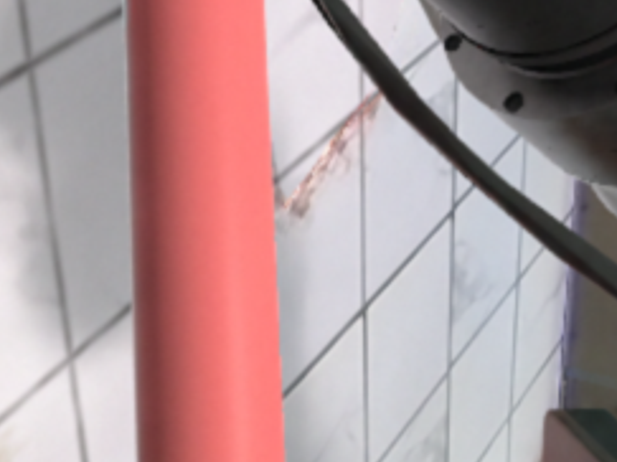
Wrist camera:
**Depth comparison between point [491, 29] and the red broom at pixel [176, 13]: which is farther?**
I think point [491, 29].

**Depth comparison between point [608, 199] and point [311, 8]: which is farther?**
I think point [311, 8].

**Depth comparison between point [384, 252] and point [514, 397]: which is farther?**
I think point [514, 397].

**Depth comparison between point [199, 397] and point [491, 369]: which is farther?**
I think point [491, 369].

